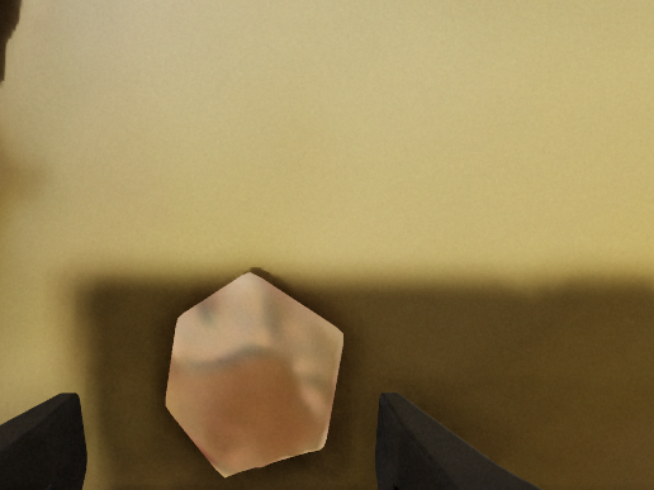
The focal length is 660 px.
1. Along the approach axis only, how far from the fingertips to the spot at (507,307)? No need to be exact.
The fingertips would draw even with the spot at (507,307) after a forward move of 0.01 metres.
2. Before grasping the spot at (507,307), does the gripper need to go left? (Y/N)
N
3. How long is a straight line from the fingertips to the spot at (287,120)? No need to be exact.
The Euclidean distance from the gripper fingertips to the spot at (287,120) is 0.05 metres.
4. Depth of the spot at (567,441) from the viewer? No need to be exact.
The range from the camera to the spot at (567,441) is 0.12 metres.
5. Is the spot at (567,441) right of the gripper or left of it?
Measured against the claw, the spot at (567,441) lies right.
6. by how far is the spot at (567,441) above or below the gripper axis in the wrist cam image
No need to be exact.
Relative to where the jaws point in the wrist view, the spot at (567,441) is 0.01 metres down.
